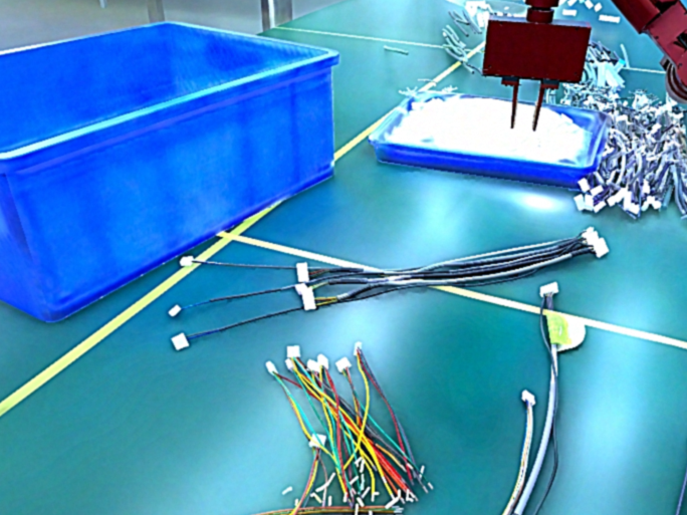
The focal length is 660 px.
Calculate the distance from the wire harness seen at (565, 336) to the spot at (393, 322). 6.6 in or so.
i need the depth for the wire harness seen at (565, 336) Close to 24.3 in.
How far into the scene is the spot at (221, 458), counting from the camera? 19.9 in or so.
Tell me the distance from the viewpoint to the spot at (393, 322). Approximately 25.9 in.
Say which is more distant from the camera: the spot at (678, 479) or the large blue plastic bin seen at (118, 185). The large blue plastic bin seen at (118, 185) is more distant.
